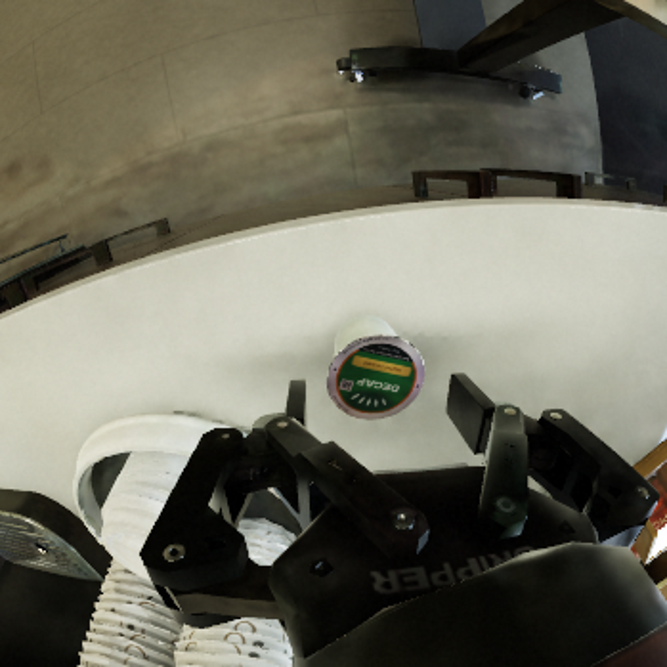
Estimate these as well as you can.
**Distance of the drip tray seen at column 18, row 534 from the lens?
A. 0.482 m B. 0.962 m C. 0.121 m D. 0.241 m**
D

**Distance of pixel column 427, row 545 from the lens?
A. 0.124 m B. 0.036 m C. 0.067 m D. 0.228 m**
C

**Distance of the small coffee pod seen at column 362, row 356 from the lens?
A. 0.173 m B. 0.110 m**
A

